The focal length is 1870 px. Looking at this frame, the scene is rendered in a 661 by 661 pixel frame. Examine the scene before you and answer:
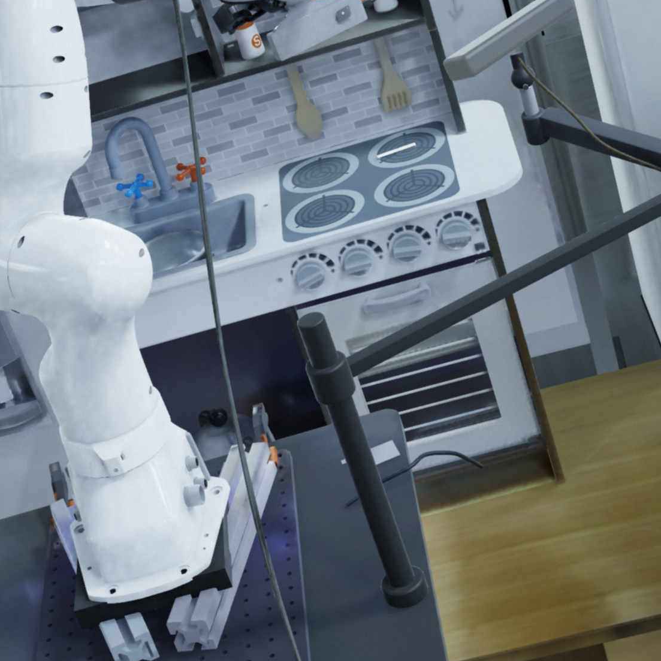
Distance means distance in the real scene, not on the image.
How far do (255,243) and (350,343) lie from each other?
20.9 centimetres

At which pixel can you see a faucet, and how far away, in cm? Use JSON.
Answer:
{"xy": [112, 143], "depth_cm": 270.1}

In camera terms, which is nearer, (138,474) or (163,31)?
(138,474)

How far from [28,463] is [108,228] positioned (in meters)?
0.970

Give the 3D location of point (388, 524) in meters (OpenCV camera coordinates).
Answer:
(0.059, 0.199, 1.929)

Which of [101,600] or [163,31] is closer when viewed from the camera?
[101,600]

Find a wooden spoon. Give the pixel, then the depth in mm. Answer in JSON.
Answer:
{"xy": [313, 124], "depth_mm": 2816}

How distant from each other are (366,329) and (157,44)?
1.711 ft

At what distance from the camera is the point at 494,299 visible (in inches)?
74.43

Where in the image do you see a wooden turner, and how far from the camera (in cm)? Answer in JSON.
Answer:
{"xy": [400, 96], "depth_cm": 279.9}

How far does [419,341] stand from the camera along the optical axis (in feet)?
6.136

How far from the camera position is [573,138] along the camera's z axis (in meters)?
2.097

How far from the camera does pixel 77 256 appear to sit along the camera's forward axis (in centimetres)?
186.2

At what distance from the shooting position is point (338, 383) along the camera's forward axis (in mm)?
1832

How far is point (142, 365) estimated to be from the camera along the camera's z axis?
201.6 centimetres

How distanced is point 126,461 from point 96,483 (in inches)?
1.69

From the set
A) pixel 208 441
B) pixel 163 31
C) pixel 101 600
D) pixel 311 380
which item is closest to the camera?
pixel 311 380

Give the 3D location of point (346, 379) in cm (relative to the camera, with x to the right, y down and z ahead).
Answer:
(1.6, 4.8, 183.7)

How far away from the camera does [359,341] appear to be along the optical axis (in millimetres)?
2715

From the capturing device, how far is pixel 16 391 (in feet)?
9.041
